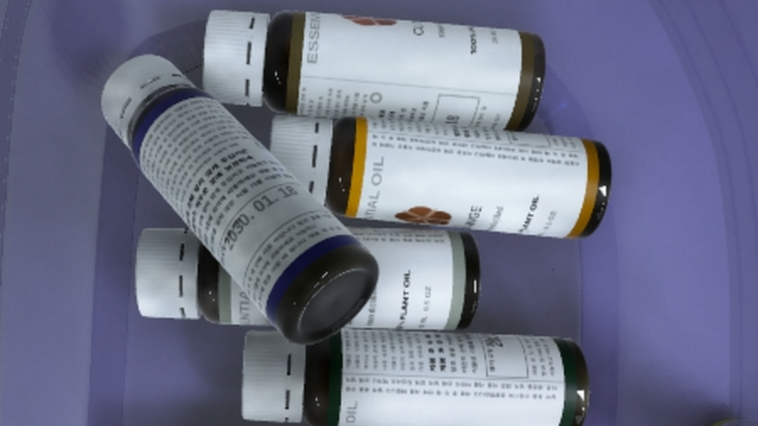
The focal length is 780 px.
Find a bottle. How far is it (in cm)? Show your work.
Position in the image: (524, 203)
Opposite edges: (329, 164), (611, 191)
Span in pixels = √((611 - 329)² + (191 - 164)²) = 283 px
True span ≈ 6.4 cm
Depth = focal length × true span / span in pixels = 780 × 6.4 / 283 = 17.6 cm
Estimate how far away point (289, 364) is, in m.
0.176
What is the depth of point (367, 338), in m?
0.179
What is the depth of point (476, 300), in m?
0.176
